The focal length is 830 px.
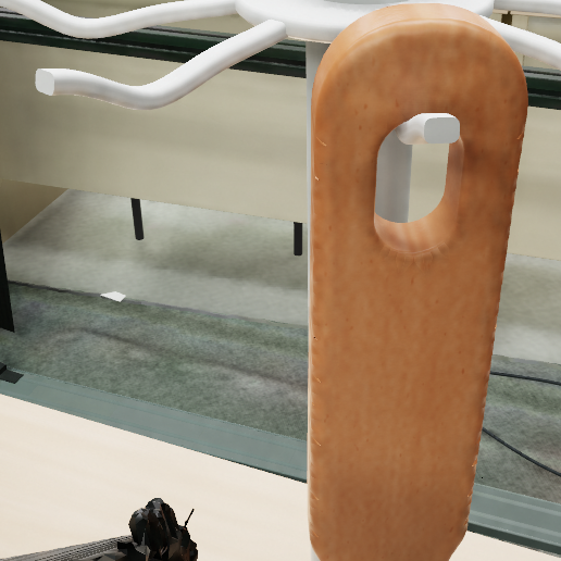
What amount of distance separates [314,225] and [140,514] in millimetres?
41

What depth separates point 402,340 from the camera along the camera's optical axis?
0.368 feet

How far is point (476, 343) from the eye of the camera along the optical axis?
11.3 centimetres

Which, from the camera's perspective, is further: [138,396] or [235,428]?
[138,396]

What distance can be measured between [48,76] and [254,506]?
516mm

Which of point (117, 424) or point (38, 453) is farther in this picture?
point (117, 424)

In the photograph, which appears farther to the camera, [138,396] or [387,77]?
[138,396]

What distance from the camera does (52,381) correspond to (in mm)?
1600

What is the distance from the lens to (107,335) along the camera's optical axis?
5.717 feet

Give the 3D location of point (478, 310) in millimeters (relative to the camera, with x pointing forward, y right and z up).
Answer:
(110, 27, -4)

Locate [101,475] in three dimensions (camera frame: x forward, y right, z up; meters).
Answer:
(0.607, -0.127, -0.138)

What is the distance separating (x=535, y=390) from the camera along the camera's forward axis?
1.555 m

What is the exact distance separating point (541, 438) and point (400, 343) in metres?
1.438

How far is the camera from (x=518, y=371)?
1.602m

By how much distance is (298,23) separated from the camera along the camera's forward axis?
11.6 cm

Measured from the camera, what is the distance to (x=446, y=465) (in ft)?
0.418

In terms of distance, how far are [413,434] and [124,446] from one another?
0.534 meters

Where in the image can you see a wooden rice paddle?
(391, 543)
